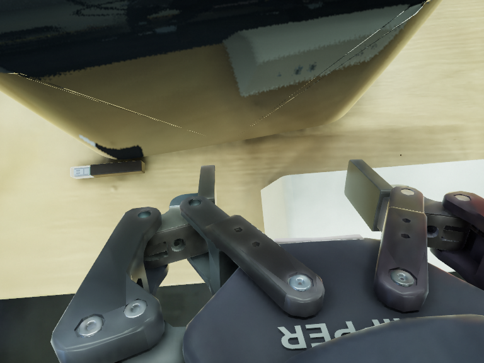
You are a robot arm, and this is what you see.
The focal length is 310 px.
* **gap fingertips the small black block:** 6.7 in
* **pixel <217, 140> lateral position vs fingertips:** left: 1.4 in
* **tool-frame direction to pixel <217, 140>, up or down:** down
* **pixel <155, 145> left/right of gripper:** left
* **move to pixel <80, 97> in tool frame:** left: 4.0 in, up: 1.6 in and forward: 0.2 in
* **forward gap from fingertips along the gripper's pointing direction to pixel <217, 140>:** 3.6 in
